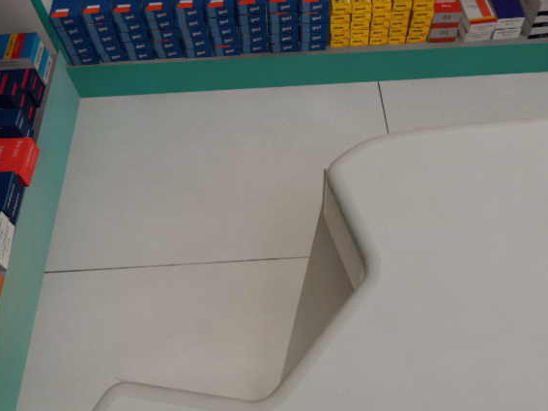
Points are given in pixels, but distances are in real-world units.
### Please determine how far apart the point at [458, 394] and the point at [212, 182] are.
About 99.4 cm.

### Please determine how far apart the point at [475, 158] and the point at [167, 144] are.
About 103.5 cm.

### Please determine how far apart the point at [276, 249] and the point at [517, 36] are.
About 72.3 cm.

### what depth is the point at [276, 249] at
About 106.5 cm.

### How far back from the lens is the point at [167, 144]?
About 122.0 cm.

